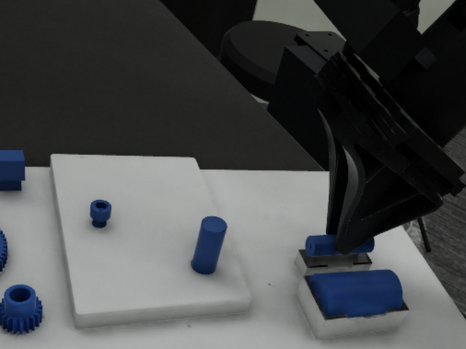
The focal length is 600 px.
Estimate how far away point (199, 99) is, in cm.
57.8
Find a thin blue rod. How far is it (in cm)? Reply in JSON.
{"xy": [328, 242], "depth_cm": 41.8}
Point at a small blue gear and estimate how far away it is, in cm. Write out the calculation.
Location: (24, 300)
Edge pixels: (19, 284), (19, 333)
Size in pixels = 333 - 284 = 49 px
Real size ≈ 2.7 cm
Depth = focal length × real size / size in pixels = 600 × 2.7 / 49 = 33.1 cm
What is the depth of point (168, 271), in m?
0.38
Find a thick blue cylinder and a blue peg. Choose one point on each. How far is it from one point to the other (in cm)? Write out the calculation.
Thick blue cylinder: at (332, 289), depth ≈ 38.3 cm
Blue peg: at (214, 236), depth ≈ 36.4 cm
Difference across the image ≈ 8.0 cm
Depth difference = 38.3 - 36.4 = 1.9 cm
Distance = √(difference across the image² + depth difference²) = √(8.0² + 1.9²) = 8.2 cm
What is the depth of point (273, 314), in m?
0.40
